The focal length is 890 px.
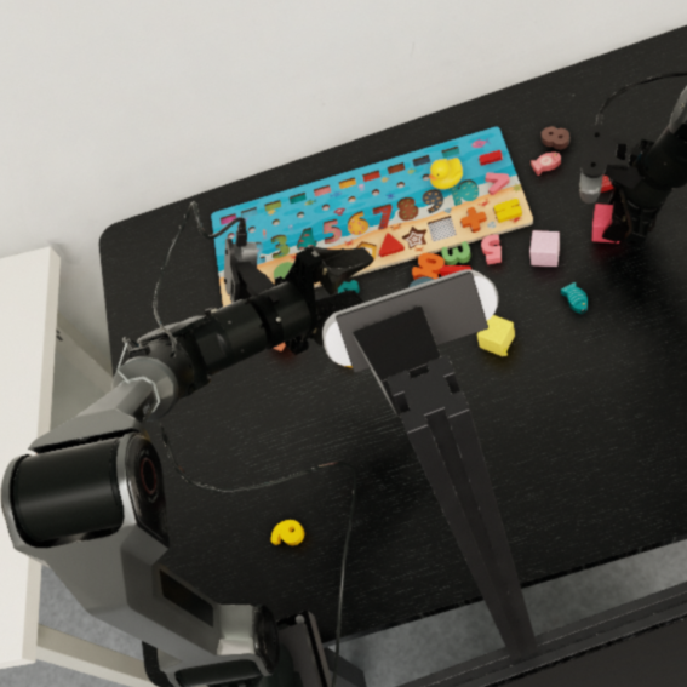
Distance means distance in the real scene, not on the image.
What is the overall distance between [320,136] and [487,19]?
0.297 metres

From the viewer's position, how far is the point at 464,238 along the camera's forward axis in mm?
1202

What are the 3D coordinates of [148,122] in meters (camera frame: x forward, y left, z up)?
(1.248, 0.275, 0.311)

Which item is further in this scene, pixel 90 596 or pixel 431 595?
pixel 431 595

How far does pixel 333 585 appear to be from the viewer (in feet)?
3.382

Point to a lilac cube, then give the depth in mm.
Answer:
(545, 250), 1132 mm

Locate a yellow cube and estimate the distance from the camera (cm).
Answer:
[504, 332], 109.1 cm

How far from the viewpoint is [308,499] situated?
1088 millimetres

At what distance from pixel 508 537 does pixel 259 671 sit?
0.340 m

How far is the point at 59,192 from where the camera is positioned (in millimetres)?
1323

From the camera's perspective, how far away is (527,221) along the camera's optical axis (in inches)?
46.90

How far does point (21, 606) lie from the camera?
1.081 metres

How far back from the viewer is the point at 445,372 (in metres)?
0.400

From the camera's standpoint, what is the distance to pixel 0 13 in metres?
1.055

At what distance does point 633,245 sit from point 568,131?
213mm

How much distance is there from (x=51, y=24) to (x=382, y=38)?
0.432 m

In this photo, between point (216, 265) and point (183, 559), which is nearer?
point (183, 559)

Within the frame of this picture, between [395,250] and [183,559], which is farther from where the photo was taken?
[395,250]

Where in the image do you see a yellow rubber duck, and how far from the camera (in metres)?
(447, 175), 1.225 metres

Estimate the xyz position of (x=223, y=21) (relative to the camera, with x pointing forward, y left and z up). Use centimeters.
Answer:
(113.3, 15.4, 41.4)
